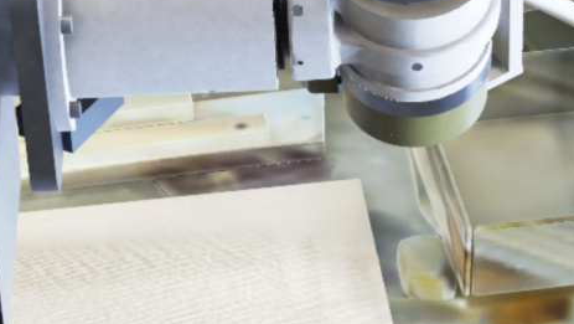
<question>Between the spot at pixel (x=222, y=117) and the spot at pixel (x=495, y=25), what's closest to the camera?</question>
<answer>spot at pixel (x=495, y=25)</answer>
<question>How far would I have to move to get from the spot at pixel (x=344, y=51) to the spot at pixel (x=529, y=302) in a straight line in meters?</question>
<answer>0.67</answer>
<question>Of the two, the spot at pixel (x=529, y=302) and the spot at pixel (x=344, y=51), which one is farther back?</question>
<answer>spot at pixel (x=529, y=302)</answer>
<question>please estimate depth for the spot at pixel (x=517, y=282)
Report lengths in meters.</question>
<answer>2.52</answer>
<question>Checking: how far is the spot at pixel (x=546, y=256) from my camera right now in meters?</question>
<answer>2.51</answer>
